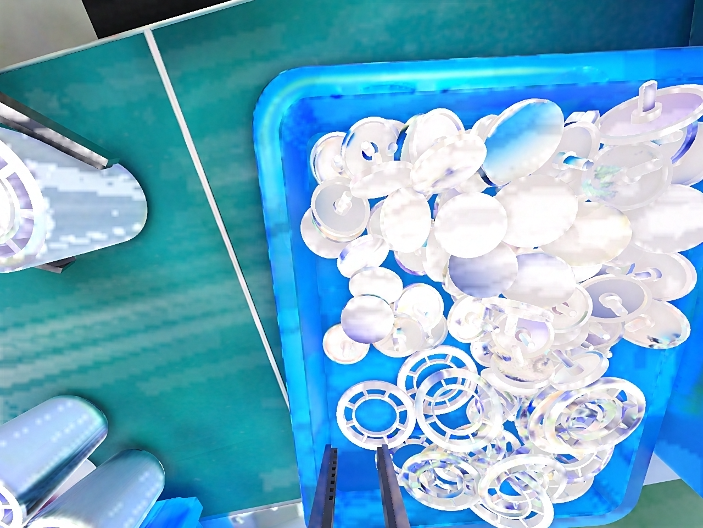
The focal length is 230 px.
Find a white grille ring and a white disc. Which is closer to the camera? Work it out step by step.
White grille ring: at (409, 427), depth ≈ 16.9 cm
White disc: at (535, 136), depth ≈ 9.7 cm
Comparison: 9.7 < 16.9
Answer: white disc
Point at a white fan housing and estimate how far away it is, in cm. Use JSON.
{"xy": [52, 223], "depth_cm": 9.1}
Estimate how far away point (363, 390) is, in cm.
16.6
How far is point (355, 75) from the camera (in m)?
0.105
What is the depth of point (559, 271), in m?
0.109
